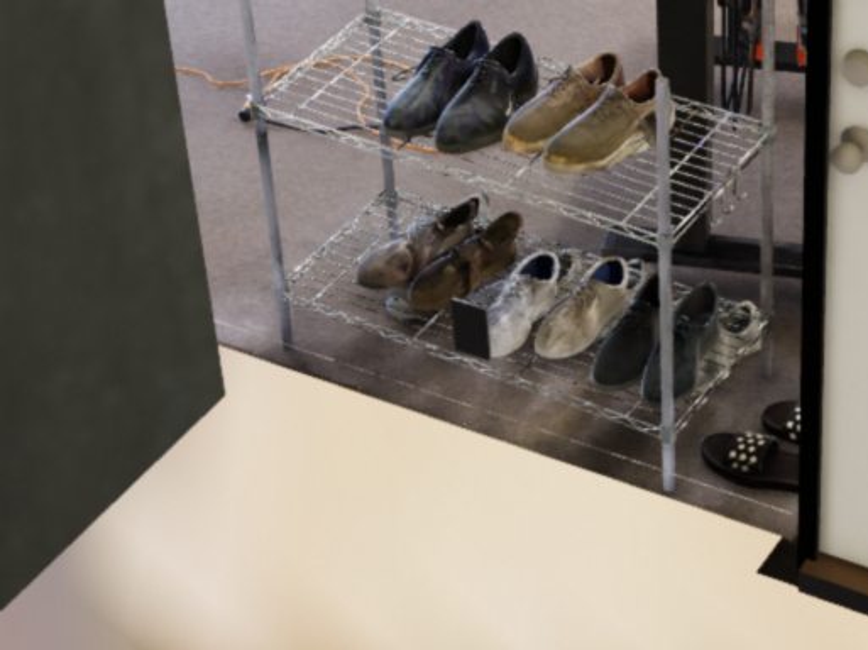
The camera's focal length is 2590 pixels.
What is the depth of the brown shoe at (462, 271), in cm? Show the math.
Actual size ≈ 26.9 cm
Opposite edges: (412, 306), (521, 230)
Size in the image = √((521 - 412)² + (306 - 230)²) = 133 px
Depth = focal length · actual size / size in the image = 2590 · 26.9 / 133 = 523.8 cm
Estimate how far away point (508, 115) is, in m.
4.75
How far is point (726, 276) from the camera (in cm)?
536.3
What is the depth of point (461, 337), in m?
4.87
